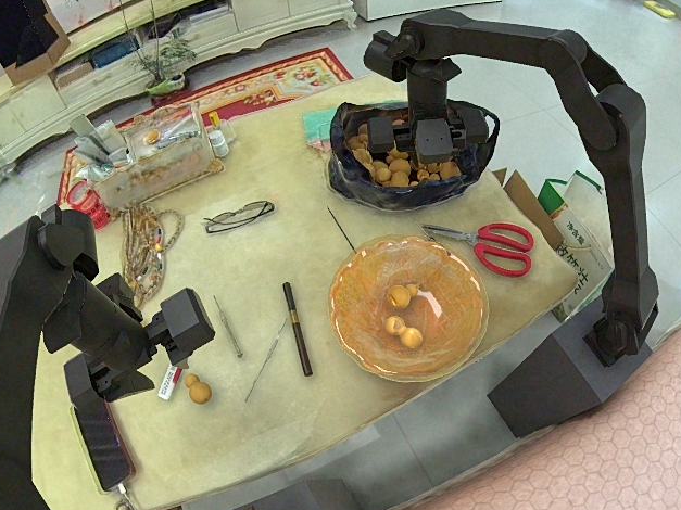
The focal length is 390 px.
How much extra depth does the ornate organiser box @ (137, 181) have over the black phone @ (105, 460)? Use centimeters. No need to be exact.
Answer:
24 centimeters
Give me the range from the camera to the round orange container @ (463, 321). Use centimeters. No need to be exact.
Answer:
52 centimeters
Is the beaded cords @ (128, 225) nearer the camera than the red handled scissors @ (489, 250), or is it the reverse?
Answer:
the red handled scissors
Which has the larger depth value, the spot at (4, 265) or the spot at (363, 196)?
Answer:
the spot at (363, 196)
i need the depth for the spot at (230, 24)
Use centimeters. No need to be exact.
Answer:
176 centimeters
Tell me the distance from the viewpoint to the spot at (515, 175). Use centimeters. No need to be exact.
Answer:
98 centimeters
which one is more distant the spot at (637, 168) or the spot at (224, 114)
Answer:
the spot at (224, 114)
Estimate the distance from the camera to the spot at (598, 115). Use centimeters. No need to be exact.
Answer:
28 centimeters
